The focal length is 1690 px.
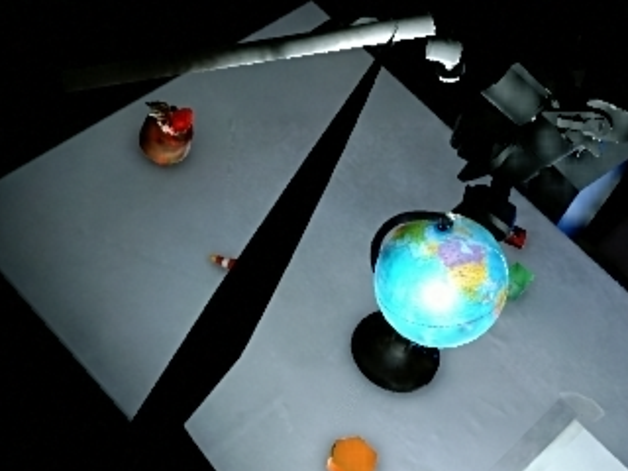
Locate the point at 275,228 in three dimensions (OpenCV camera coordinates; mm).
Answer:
(-26, -5, 1172)

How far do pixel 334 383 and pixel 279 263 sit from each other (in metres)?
0.544

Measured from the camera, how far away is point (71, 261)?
1.813m

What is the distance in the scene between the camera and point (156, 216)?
188.0 cm

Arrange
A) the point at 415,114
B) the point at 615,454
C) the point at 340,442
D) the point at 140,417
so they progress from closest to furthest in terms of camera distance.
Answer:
the point at 140,417 < the point at 340,442 < the point at 615,454 < the point at 415,114

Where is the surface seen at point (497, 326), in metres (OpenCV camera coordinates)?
(0.210, 0.105, 1.935)

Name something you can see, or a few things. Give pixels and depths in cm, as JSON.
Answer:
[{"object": "globe", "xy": [456, 261], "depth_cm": 169.2}]

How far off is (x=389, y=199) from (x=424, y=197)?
0.047 m

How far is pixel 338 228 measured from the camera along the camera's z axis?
6.390ft

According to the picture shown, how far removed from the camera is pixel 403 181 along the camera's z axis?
79.50 inches

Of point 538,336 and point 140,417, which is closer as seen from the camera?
point 140,417

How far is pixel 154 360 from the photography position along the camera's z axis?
1774 mm

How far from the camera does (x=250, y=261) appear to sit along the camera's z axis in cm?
115.7

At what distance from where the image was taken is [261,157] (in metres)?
1.974

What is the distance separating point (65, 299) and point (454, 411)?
0.432 meters

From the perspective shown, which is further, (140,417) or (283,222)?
(283,222)

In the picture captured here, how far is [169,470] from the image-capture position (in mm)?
1532

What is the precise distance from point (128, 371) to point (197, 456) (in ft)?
0.695
